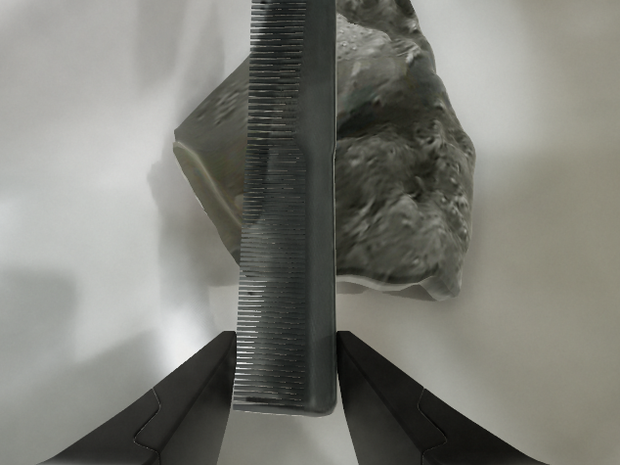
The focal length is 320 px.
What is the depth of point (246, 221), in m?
0.109
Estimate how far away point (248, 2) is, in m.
0.183
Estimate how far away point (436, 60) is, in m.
0.231
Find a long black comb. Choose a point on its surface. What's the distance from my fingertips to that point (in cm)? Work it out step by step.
Where the fingertips would meet: pixel (281, 347), depth ≈ 10.2 cm
Long black comb: pixel (296, 93), depth ≈ 11.6 cm
Ahead = object depth - fingertip depth = 11.6 - 10.2 = 1.4 cm
Right of the fingertips ≈ 0.6 cm
Down from the fingertips ≈ -8.4 cm
Straight-line distance = √(ahead² + right² + down²) = √(1.4² + 0.6² + (-8.4)²) = 8.5 cm
